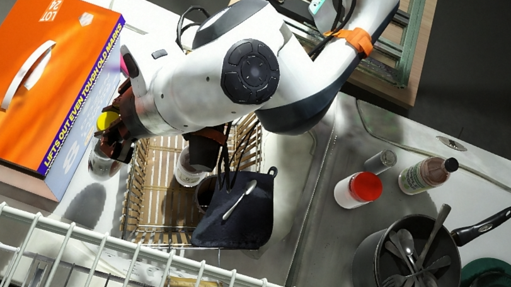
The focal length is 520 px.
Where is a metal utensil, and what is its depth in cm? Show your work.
Location: (440, 218)
Endpoints: (416, 267), (447, 204)
Apparent size = √((447 - 416)² + (267 - 204)²) = 70 px
Physical size ≈ 14.4 cm
Distance from the camera = focal length × physical size / apparent size = 520 × 14.4 / 70 = 107.0 cm
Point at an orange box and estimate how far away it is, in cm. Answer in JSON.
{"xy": [23, 70], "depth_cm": 77.6}
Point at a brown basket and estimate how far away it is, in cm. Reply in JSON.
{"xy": [138, 201], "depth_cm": 104.3}
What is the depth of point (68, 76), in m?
0.812
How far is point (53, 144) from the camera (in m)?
0.770
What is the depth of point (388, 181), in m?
1.238
